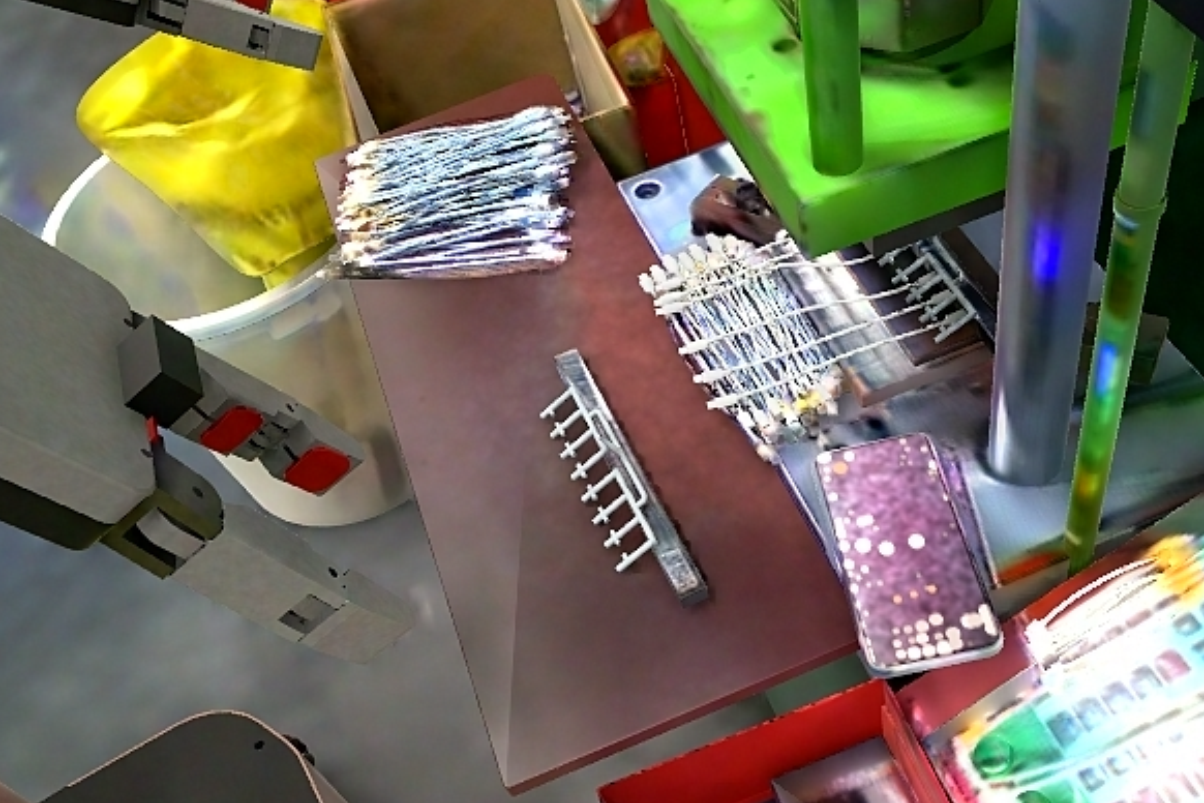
Measured across, the purple patterned phone comes to 3 inches.
Seen from the camera, the grey metal bar at [671, 566] lies at a depth of 29 inches.
In camera coordinates, the purple patterned phone has a depth of 28 inches.
